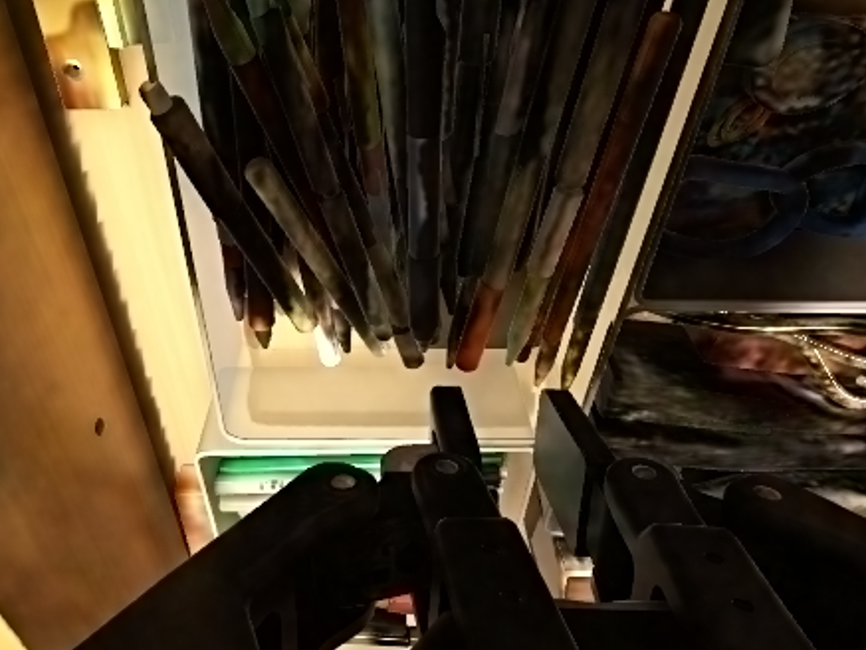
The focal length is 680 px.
| the spot at (139,302) forward distance from tips along the approach axis (cm) | 13.8 |
| pre-approach TCP alignment for the loose pen @ (595,84) (cm) | 3.2 to the right; 8.0 up |
| the spot at (748,92) L/R of the gripper | right |
| the spot at (139,302) left/right of gripper | left |
